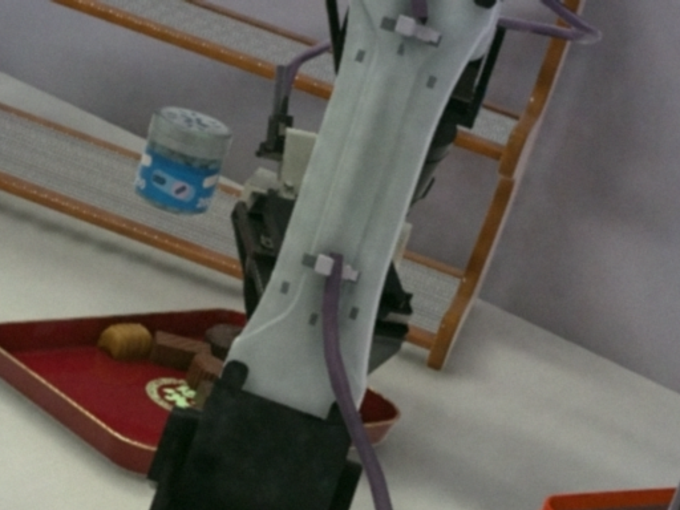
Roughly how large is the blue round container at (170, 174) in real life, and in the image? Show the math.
True size ≈ 5.9 cm
Opposite edges: (139, 168), (214, 191)
Size in the image = √((214 − 139)² + (191 − 168)²) = 78 px
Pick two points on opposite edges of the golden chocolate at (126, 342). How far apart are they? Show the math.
True size ≈ 3.5 cm
Opposite edges: (98, 342), (152, 342)
Size in the image = 152 − 98 = 54 px
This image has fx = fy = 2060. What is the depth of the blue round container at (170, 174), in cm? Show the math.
Depth = focal length × true size / size in the image = 2060 × 5.9 / 78 = 155.8 cm
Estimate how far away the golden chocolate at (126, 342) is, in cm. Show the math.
Depth = focal length × true size / size in the image = 2060 × 3.5 / 54 = 133.5 cm
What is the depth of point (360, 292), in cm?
86.8
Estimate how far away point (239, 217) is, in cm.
123.9
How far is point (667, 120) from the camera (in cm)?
155.6
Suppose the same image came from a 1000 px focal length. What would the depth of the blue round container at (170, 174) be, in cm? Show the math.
Depth = focal length × true size / size in the image = 1000 × 5.9 / 78 = 75.6 cm
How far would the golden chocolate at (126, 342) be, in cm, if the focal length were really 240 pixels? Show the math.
Depth = focal length × true size / size in the image = 240 × 3.5 / 54 = 15.6 cm
